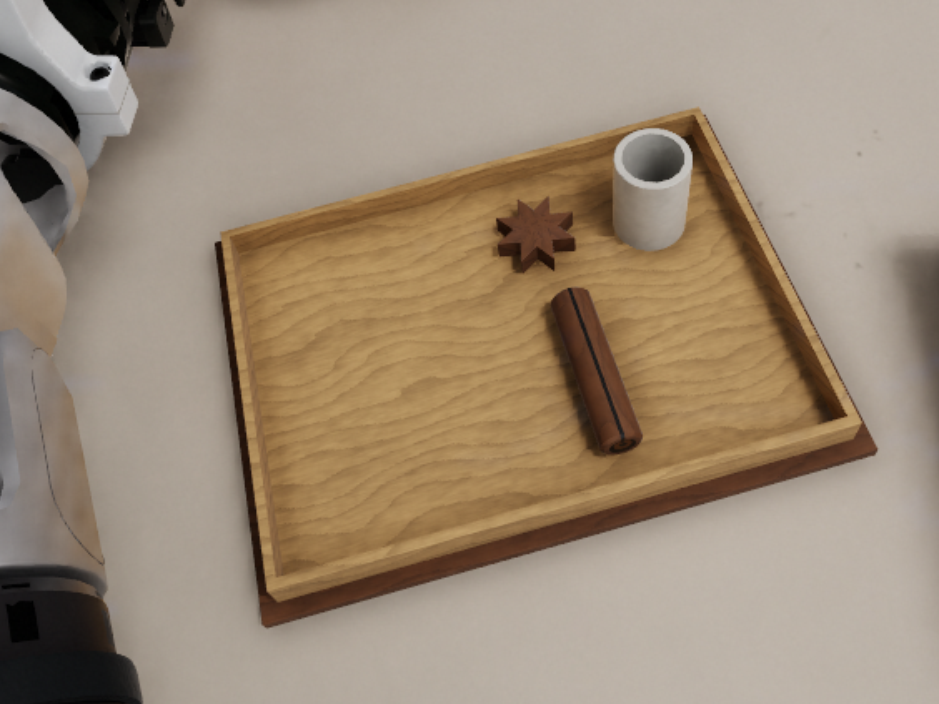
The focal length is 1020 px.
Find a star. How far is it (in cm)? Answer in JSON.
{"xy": [530, 243], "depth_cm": 33.1}
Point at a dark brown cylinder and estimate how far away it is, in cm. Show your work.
Position in the image: (590, 332)
Opposite edges: (567, 287), (625, 452)
Size in the image = sqrt((625 - 567)^2 + (452 - 287)^2) = 175 px
Real size: about 5.3 cm
Depth = focal length * real size / size in the image = 1020 * 5.3 / 175 = 30.9 cm
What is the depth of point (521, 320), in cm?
32.4
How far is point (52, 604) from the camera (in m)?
0.175
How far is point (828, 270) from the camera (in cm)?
32.9
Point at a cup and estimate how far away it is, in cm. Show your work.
Position in the image: (651, 165)
Opposite edges: (652, 128), (652, 251)
Size in the image = 251 - 128 = 123 px
Real size: about 4.1 cm
Depth = focal length * real size / size in the image = 1020 * 4.1 / 123 = 34.0 cm
